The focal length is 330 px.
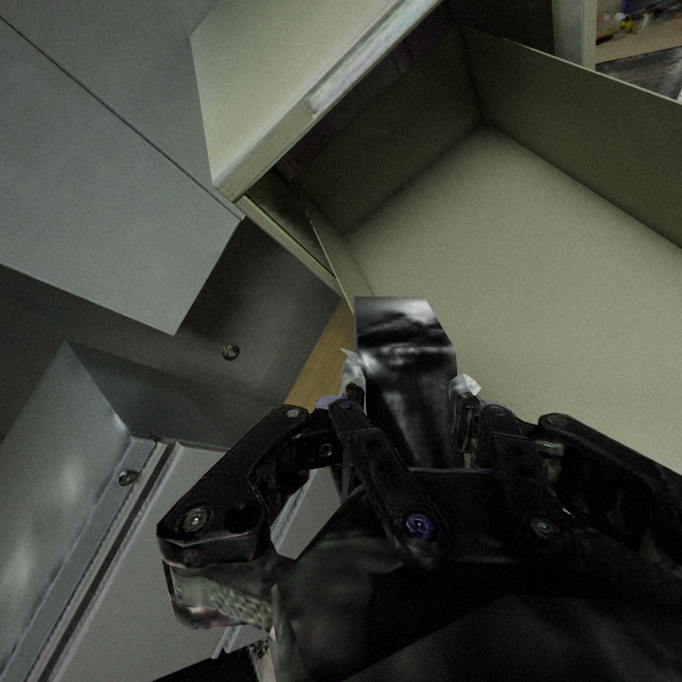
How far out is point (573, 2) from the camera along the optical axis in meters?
0.311

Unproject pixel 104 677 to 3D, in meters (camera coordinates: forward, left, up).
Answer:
(0.462, 0.329, -0.469)

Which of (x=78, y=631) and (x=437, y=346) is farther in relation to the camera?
(x=78, y=631)

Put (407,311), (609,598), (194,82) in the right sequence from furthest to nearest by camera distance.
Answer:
(194,82) → (407,311) → (609,598)

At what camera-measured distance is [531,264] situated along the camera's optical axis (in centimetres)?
43.5

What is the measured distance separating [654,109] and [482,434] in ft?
1.177

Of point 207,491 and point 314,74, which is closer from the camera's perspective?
point 207,491

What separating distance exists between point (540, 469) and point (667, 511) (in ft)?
0.090

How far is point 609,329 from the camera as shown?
362 millimetres

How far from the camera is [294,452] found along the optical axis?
0.374 feet

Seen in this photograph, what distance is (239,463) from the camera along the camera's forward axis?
8.9 centimetres

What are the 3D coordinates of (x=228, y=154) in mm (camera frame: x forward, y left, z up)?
(337, 115, 189)

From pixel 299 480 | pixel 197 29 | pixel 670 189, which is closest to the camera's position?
pixel 299 480

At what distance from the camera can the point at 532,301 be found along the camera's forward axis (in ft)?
1.369

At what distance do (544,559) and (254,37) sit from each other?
0.616m

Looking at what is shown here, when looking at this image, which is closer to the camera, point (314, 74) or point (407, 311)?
point (407, 311)

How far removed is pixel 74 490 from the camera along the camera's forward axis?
0.436 meters

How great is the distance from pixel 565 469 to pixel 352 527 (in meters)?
0.091

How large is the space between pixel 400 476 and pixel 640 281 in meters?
0.433

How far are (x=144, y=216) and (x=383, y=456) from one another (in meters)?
0.901

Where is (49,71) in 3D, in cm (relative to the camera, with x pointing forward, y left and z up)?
(61.1, 53.7, 49.6)

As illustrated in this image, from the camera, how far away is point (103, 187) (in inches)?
28.10

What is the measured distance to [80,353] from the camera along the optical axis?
656 millimetres
